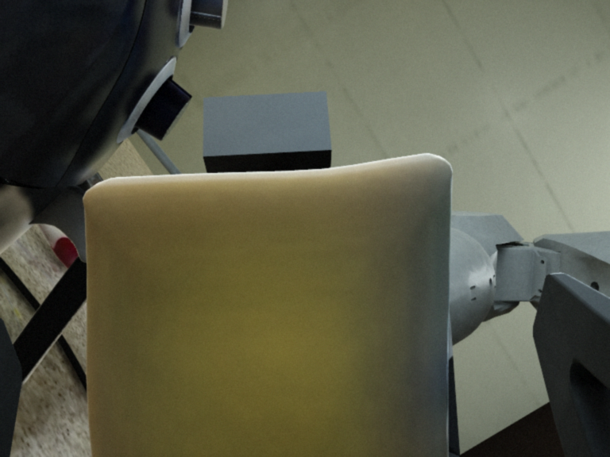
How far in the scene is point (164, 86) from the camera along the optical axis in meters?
0.382

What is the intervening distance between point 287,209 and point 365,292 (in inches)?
0.82

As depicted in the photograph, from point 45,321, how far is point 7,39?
18.8cm

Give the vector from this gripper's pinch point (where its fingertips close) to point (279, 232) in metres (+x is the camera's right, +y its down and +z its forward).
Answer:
(0.000, -0.015, 0.008)

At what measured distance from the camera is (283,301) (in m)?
0.126

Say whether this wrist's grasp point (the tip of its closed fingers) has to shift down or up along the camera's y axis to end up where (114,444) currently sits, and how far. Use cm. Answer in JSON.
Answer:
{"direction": "down", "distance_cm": 2.5}

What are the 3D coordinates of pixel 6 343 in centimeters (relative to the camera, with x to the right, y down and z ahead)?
(-4.9, 1.9, 11.3)

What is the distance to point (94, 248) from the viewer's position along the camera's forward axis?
0.409ft

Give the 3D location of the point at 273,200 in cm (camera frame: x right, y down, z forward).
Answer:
(-0.6, -0.5, 12.4)

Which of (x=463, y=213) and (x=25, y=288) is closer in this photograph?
(x=25, y=288)

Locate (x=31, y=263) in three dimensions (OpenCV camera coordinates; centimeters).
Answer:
(-24.3, 3.1, 61.3)

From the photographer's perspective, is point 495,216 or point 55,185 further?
point 495,216

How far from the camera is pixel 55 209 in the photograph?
0.386 m

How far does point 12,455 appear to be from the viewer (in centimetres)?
43.8

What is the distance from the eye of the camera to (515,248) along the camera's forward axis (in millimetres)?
690

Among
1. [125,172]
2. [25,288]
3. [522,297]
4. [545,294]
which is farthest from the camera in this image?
[125,172]

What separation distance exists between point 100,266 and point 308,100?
0.126 m

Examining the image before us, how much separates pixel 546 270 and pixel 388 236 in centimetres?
60.4

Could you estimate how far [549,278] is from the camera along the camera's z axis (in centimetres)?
11.2

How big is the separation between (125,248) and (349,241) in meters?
0.040

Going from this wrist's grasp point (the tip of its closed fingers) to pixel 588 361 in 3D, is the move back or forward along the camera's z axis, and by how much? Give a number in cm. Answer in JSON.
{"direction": "back", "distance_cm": 1.7}

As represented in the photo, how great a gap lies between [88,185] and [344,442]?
0.969 feet

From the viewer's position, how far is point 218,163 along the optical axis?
0.228m

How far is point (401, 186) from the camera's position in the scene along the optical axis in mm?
124

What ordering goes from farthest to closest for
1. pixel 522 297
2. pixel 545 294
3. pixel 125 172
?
pixel 125 172
pixel 522 297
pixel 545 294

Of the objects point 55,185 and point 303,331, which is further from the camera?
point 55,185

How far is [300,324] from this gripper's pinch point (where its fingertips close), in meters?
0.012
